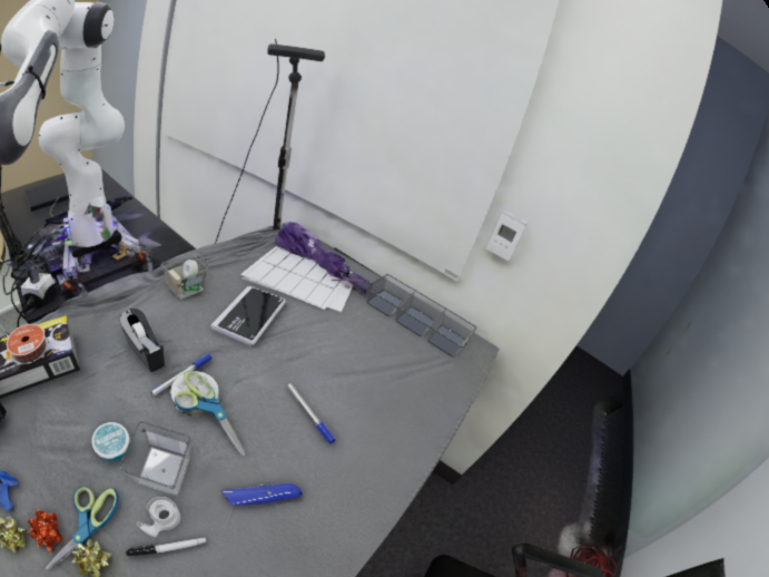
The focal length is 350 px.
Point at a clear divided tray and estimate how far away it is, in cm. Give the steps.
Position in the image: (413, 309)
Endpoints: (370, 285), (466, 342)
Span in the image = sqrt((466 - 370)**2 + (342 - 285)**2) = 112 px
Real span ~ 33.8 cm
Depth = focal length * real span / span in the image = 350 * 33.8 / 112 = 105.6 cm
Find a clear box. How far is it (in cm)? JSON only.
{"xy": [196, 282], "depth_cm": 87.4}
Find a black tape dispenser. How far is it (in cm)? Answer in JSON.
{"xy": [134, 315], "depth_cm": 70.8}
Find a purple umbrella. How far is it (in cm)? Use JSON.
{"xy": [295, 244], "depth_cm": 114.6}
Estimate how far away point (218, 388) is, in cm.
69.0
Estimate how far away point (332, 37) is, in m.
0.927
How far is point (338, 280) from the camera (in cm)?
109.4
